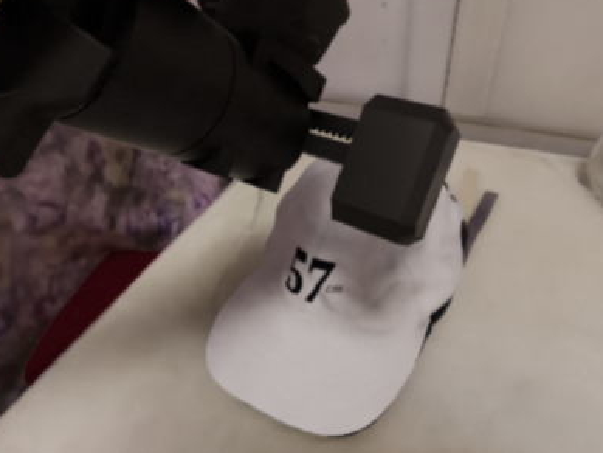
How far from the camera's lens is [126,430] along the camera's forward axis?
38.3 cm

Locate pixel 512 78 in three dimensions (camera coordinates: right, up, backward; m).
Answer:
(0.326, 0.229, -0.686)

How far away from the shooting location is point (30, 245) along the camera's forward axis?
709mm

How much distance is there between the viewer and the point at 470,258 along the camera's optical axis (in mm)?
498

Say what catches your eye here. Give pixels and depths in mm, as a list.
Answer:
- grey strip (473, 225): 527 mm

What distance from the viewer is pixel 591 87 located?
25.44 inches

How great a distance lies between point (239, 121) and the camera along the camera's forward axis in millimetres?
172

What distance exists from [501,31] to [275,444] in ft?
2.06

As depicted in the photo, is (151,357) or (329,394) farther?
(151,357)

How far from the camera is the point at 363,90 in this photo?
816 mm

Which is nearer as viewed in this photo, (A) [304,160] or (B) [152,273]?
(B) [152,273]

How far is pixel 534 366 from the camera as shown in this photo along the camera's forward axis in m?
0.40

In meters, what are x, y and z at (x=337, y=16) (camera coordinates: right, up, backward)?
(0.017, 0.101, -0.211)

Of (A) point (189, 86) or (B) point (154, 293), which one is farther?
(B) point (154, 293)

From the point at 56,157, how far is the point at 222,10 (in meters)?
0.56

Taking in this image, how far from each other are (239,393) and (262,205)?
29.9 centimetres

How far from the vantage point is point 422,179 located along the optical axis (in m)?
0.19

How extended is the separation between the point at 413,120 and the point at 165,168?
789 mm
